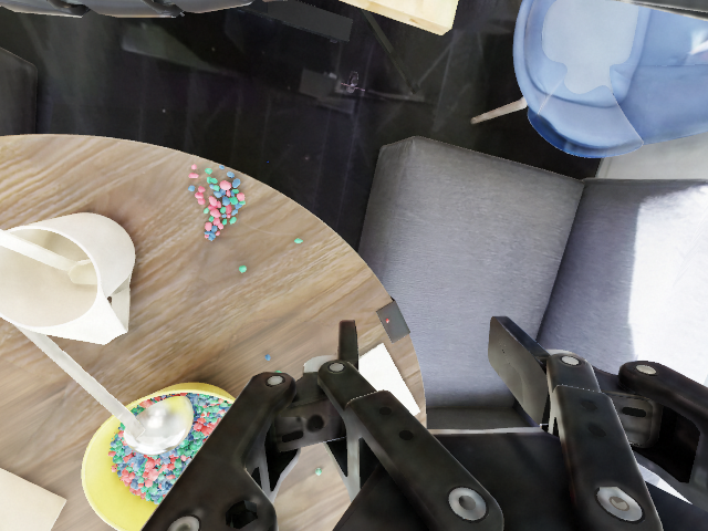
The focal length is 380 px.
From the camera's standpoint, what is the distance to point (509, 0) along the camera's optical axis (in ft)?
4.858

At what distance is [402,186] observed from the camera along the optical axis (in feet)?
3.905

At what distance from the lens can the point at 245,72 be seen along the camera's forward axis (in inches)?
50.35

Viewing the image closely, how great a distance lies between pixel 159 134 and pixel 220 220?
1.083m

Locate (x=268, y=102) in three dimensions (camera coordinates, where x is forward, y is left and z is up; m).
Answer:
(1.321, 0.306, 0.578)

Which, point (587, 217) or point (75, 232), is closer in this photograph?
point (75, 232)

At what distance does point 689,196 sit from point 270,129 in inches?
50.13

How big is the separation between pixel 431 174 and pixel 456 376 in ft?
2.388

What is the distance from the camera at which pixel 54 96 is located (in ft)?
3.750

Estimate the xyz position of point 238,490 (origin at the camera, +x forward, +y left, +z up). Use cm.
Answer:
(7.2, 2.3, -4.4)

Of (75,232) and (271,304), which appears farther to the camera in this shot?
(271,304)

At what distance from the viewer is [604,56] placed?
4.320 feet

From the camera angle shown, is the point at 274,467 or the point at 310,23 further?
the point at 310,23

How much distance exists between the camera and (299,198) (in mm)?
1430

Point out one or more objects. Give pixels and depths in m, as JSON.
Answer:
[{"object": "cream utensil", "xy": [73, 268], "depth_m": 0.331}, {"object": "silver ladle", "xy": [144, 435], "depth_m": 0.334}, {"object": "yellow bowl", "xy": [103, 485], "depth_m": 0.366}]

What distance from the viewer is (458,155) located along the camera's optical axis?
3.964 feet

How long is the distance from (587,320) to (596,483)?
1377 mm

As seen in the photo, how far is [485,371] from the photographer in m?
1.415
